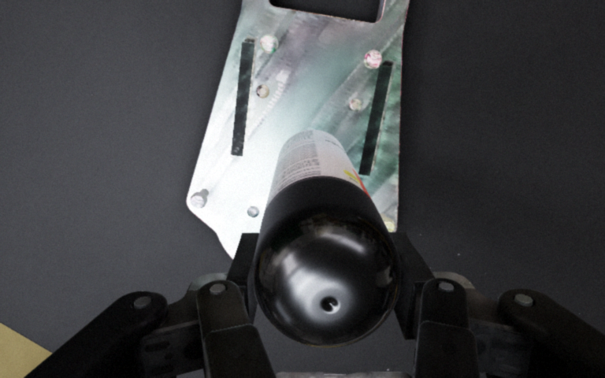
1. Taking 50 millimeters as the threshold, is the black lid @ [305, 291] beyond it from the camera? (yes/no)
yes
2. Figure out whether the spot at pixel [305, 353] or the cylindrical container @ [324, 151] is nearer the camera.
the cylindrical container @ [324, 151]
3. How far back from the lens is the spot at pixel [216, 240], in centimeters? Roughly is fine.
37 centimeters
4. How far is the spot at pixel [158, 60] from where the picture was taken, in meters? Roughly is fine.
0.32 meters
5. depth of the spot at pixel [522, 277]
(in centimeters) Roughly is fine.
39 centimeters
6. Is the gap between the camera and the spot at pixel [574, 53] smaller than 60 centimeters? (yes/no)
yes
